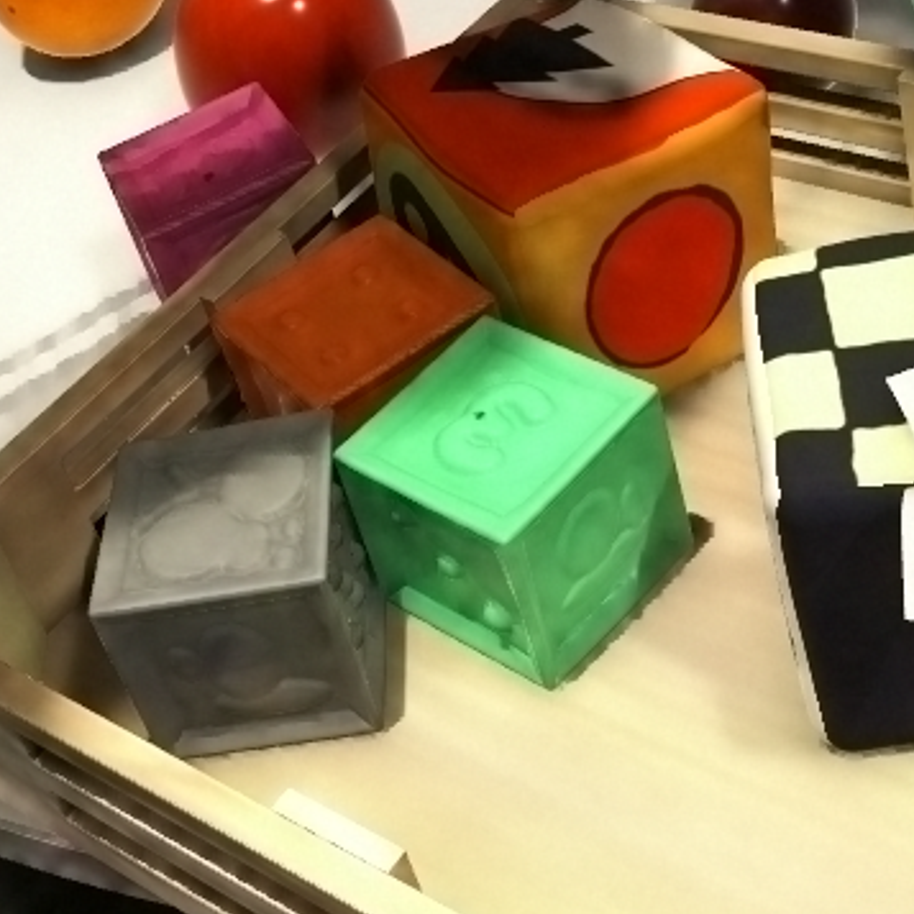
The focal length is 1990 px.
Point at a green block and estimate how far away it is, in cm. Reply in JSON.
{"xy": [505, 556], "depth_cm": 42.9}
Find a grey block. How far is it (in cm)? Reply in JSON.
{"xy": [188, 608], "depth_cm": 43.5}
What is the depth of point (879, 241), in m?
0.43
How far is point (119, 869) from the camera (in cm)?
45.0
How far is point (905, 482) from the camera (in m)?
0.38
